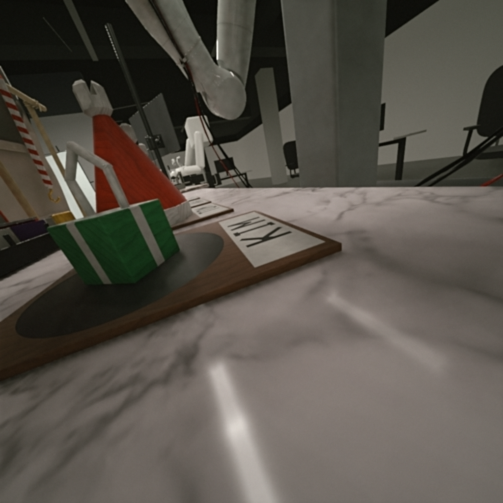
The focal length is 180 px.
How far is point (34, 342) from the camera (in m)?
0.07
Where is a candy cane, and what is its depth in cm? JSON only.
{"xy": [10, 99], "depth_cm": 43.0}
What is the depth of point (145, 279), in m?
0.09
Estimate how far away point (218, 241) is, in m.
0.12
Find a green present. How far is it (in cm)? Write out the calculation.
Pixel: (88, 249)
Edge pixels: (65, 161), (145, 275)
Apparent span = √((145 - 65)² + (275 - 161)²) = 139 px
Real span ≈ 6.7 cm
Distance = focal length · real span / apparent span = 180 · 6.7 / 139 = 8.7 cm
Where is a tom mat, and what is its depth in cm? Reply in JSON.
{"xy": [202, 211], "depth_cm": 24.9}
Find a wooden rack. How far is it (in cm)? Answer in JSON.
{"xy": [33, 103], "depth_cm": 54.3}
